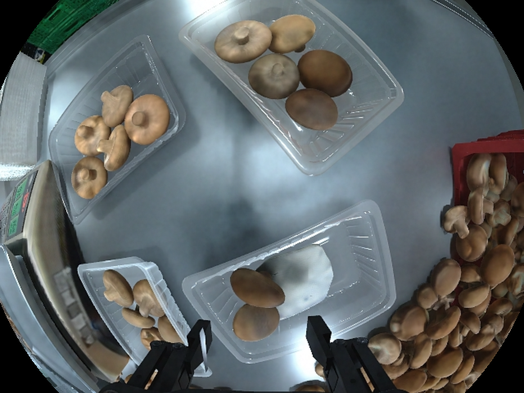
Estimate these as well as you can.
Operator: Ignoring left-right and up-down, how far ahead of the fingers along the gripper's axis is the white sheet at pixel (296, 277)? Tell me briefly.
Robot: Approximately 7.6 centimetres.
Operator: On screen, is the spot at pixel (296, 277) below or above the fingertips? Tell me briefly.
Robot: The spot at pixel (296, 277) appears above the fingertips in the photo.
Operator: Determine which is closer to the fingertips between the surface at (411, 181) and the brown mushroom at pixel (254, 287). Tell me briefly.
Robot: The brown mushroom at pixel (254, 287) is the nearer one.
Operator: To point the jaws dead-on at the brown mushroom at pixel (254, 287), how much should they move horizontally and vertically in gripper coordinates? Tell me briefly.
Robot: You'd move 0.4 centimetres to the left and 1.0 centimetres up.
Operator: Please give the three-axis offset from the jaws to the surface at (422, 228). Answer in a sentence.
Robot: Travel 19.1 centimetres to the right, 4.4 centimetres up and 8.0 centimetres forward.
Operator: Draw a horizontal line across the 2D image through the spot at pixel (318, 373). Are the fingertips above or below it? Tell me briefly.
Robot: In the 2D image, the fingertips are above the spot at pixel (318, 373).
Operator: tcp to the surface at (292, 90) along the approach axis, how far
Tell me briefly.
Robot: That'd be 3.9 centimetres.
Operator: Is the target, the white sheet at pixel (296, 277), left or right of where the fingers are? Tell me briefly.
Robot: It's right for the white sheet at pixel (296, 277).
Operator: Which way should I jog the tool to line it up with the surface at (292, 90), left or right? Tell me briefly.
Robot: For the surface at (292, 90), it's right.
